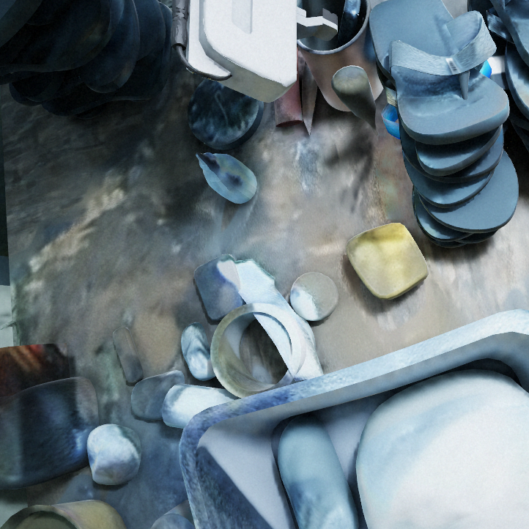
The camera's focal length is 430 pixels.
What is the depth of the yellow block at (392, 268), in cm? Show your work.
True span ≈ 7.4 cm
Endpoints: (369, 230), (406, 291)
Apparent span = √((406 - 369)² + (291 - 230)²) = 71 px
Distance from the camera = focal length × true span / apparent span = 430 × 7.4 / 71 = 44.8 cm
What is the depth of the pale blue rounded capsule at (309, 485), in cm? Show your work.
True span ≈ 6.2 cm
Endpoints: (287, 493), (344, 473)
Apparent span = √((344 - 287)² + (493 - 473)²) = 60 px
Distance from the camera = focal length × true span / apparent span = 430 × 6.2 / 60 = 44.4 cm
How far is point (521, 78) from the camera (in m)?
0.351
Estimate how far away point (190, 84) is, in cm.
56.6
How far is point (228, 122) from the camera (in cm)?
52.4
